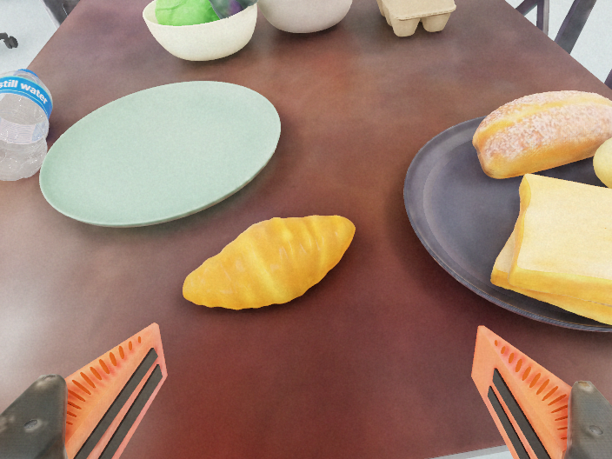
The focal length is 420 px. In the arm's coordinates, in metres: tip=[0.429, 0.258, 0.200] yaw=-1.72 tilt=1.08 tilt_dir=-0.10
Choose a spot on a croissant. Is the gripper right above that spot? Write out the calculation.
Croissant: pixel (234, 281)
Where the gripper would land: (338, 407)
Error right in the image ~ -0.078 m
Error up in the image ~ 0.085 m
Image right, in the arm's axes = (cos(yaw), sin(yaw)) = (cos(-1.72), sin(-1.72)) = (-0.149, -0.989)
Image up, in the arm's axes = (-sin(yaw), cos(yaw)) = (0.989, -0.149)
Move = error right * image right + error up * image up = -0.078 * (-0.149, -0.989) + 0.085 * (0.989, -0.149) = (0.096, 0.064) m
Goal = tip + move = (0.429, 0.258) + (0.096, 0.064) = (0.525, 0.322) m
Length of the move = sqrt(0.096**2 + 0.064**2) = 0.115 m
Lined up (within 0.02 m)? 0.115 >= 0.02, so no
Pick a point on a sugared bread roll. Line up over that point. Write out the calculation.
Sugared bread roll: pixel (513, 135)
Where the gripper would land: (338, 407)
Error right in the image ~ 0.162 m
Error up in the image ~ 0.215 m
Image right, in the arm's axes = (cos(yaw), sin(yaw)) = (cos(-1.72), sin(-1.72)) = (-0.149, -0.989)
Image up, in the arm's axes = (-sin(yaw), cos(yaw)) = (0.989, -0.149)
Move = error right * image right + error up * image up = 0.162 * (-0.149, -0.989) + 0.215 * (0.989, -0.149) = (0.188, -0.192) m
Goal = tip + move = (0.429, 0.258) + (0.188, -0.192) = (0.617, 0.066) m
Length of the move = sqrt(0.188**2 + (-0.192)**2) = 0.269 m
Lined up to begin with (within 0.02 m)? 0.269 >= 0.02, so no
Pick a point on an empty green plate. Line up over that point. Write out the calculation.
Empty green plate: pixel (149, 131)
Where the gripper would land: (338, 407)
Error right in the image ~ -0.231 m
Error up in the image ~ 0.331 m
Image right, in the arm's axes = (cos(yaw), sin(yaw)) = (cos(-1.72), sin(-1.72)) = (-0.149, -0.989)
Image up, in the arm's axes = (-sin(yaw), cos(yaw)) = (0.989, -0.149)
Move = error right * image right + error up * image up = -0.231 * (-0.149, -0.989) + 0.331 * (0.989, -0.149) = (0.362, 0.179) m
Goal = tip + move = (0.429, 0.258) + (0.362, 0.179) = (0.791, 0.437) m
Length of the move = sqrt(0.362**2 + 0.179**2) = 0.404 m
Lined up to begin with (within 0.02 m)? 0.404 >= 0.02, so no
